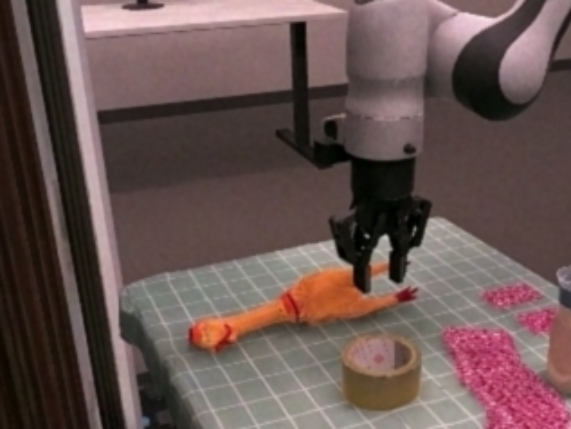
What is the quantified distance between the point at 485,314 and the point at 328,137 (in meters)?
0.38

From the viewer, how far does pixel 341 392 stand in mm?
995

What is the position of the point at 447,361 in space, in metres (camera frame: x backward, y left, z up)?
(-1.049, -0.213, -0.193)

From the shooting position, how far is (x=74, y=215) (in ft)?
5.19

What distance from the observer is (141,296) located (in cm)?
125.6

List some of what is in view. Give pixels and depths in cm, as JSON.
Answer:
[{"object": "beige bottle", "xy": [566, 346], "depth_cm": 94.6}, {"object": "yellow tape roll", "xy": [377, 357], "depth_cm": 102.3}, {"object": "orange rubber chicken", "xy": [305, 300], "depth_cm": 113.1}]

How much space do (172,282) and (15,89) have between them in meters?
0.75

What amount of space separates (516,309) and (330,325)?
10.82 inches

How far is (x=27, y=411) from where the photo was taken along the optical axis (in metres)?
0.52

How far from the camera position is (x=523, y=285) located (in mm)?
1232

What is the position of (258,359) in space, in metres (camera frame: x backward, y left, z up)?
(-1.076, 0.035, -0.192)

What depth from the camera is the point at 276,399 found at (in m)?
0.99

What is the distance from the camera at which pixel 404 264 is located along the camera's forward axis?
1.00m

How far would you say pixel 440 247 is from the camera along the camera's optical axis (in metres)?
1.38

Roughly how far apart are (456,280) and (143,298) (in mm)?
483
